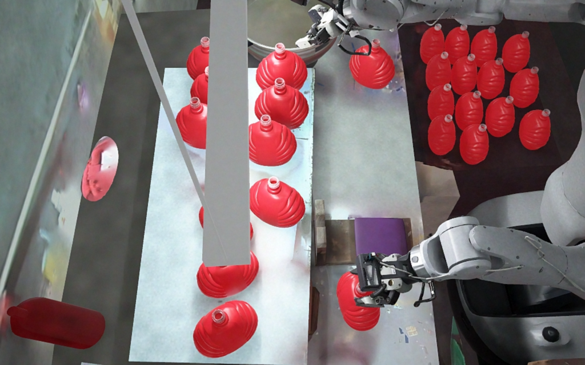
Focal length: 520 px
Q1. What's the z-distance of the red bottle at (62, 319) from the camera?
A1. Roughly 108.0 cm from the viewpoint.

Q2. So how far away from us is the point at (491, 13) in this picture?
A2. Around 117.5 cm.

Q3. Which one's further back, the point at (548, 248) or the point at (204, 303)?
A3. Probably the point at (204, 303).

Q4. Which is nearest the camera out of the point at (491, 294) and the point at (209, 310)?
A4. The nearer one is the point at (209, 310).

